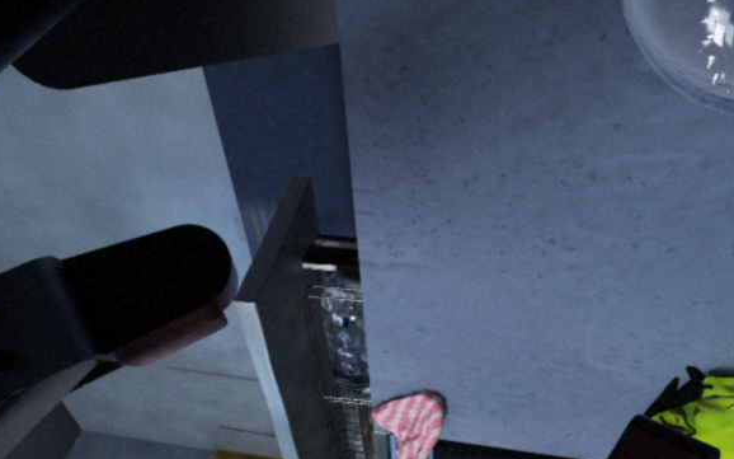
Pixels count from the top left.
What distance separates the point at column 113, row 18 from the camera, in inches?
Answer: Estimated at 35.2 in.
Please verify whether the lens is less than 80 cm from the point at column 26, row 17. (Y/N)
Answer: Y
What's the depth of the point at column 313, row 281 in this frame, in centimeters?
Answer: The point at column 313, row 281 sits about 112.6 cm away.
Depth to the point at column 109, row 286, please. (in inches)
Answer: The depth is 4.7 in.
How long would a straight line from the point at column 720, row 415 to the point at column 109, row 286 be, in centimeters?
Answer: Close to 57.4 cm.
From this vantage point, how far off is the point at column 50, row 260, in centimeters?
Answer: It's roughly 11.4 cm from the lens.
